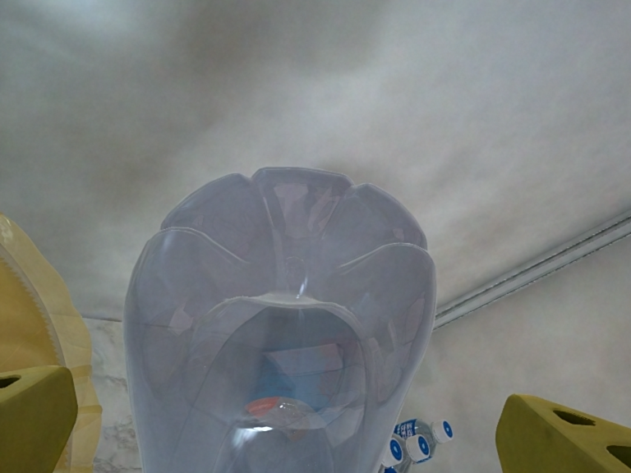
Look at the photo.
Operator: Tell me which of the spot at (419, 388) and the plastic bottle located at (255, 339) is more distant from the lens.
Robot: The spot at (419, 388).
Operator: Tell me how far into the scene the spot at (586, 6) sits, measured from the camera.
Robot: 32.8 cm.
Operator: Which of these is closer to the viewer: the spot at (405, 125) or the spot at (495, 325)?
Robot: The spot at (405, 125).
